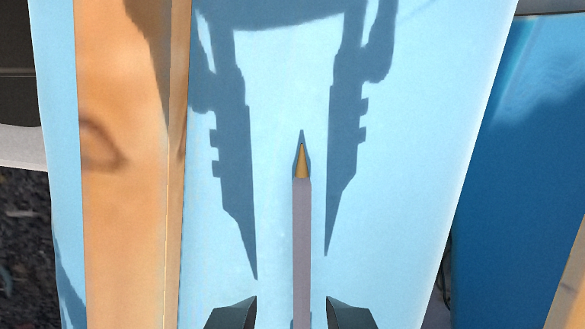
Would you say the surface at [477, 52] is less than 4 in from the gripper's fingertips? No
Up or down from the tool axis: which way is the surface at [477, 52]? up
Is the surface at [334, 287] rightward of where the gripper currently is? Yes
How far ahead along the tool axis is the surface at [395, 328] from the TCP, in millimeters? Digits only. 56
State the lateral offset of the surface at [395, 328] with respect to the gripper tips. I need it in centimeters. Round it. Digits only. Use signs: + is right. +6
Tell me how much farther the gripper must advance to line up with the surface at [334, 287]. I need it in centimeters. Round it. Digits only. 2
